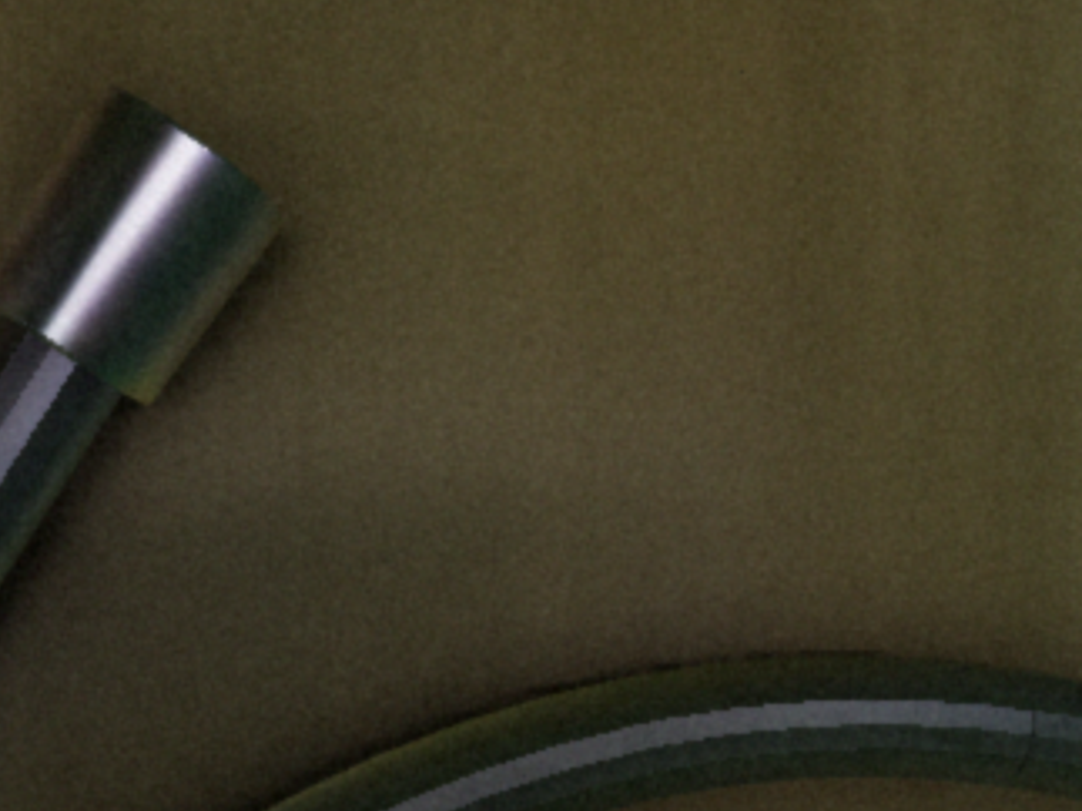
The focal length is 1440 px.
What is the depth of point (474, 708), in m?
0.174
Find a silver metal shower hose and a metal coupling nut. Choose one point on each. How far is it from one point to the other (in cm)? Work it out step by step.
Silver metal shower hose: pixel (490, 792), depth ≈ 15.9 cm
Metal coupling nut: pixel (165, 269), depth ≈ 14.4 cm
Difference in the image plane ≈ 6.3 cm
Depth difference = 15.9 - 14.4 = 1.5 cm
Total distance = sqrt(difference in the image plane^2 + depth difference^2) = sqrt(6.3^2 + 1.5^2) = 6.5 cm
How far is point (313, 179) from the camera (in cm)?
16.8
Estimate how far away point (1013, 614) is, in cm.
18.6
